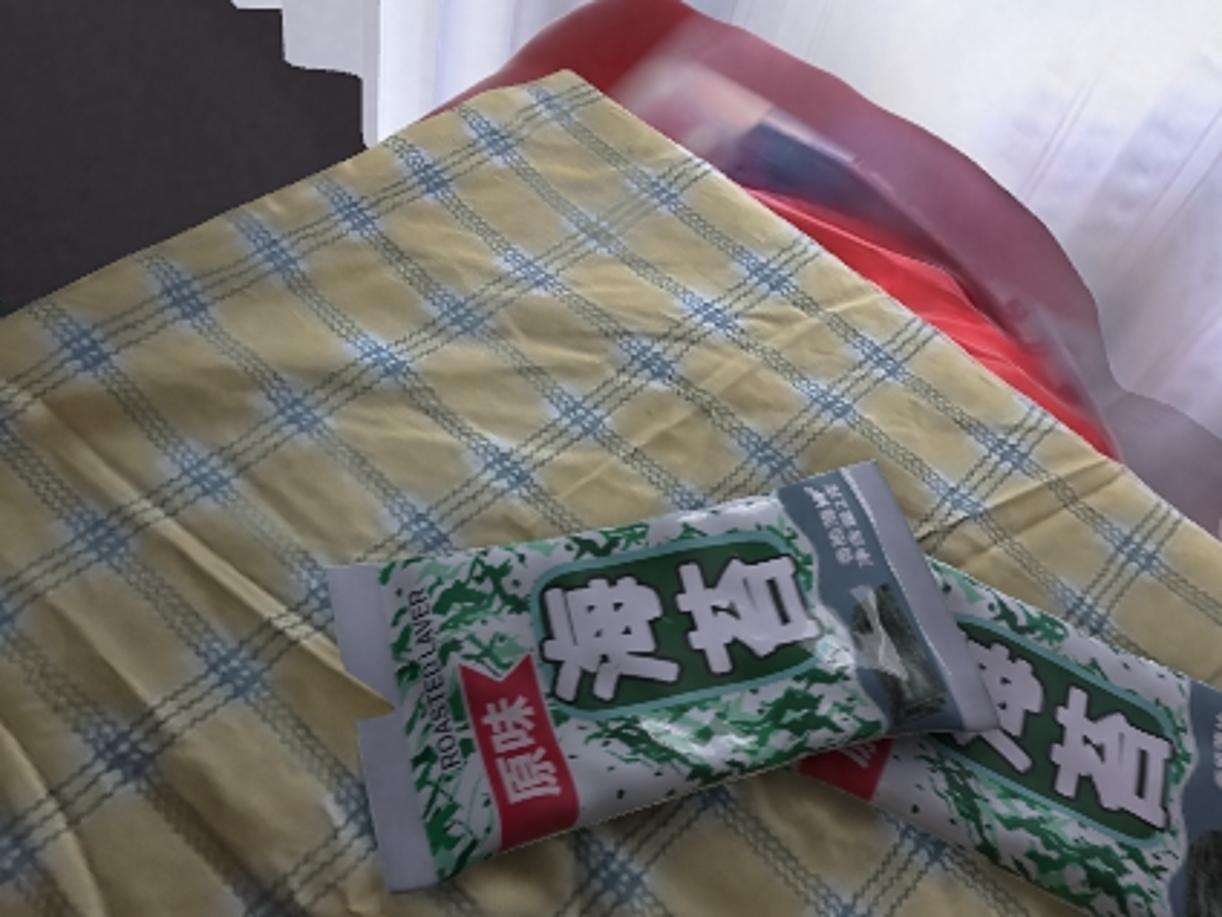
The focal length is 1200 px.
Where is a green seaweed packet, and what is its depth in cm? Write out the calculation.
Pixel: (502, 641)
Endpoints: (358, 732), (950, 613)
Size in pixels = √((950 - 358)² + (732 - 613)²) = 604 px
Actual size ≈ 14.7 cm
Distance from the camera = focal length · actual size / size in pixels = 1200 · 14.7 / 604 = 29.2 cm
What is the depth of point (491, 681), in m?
0.279
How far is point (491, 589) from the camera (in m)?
0.292
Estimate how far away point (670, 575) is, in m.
0.299
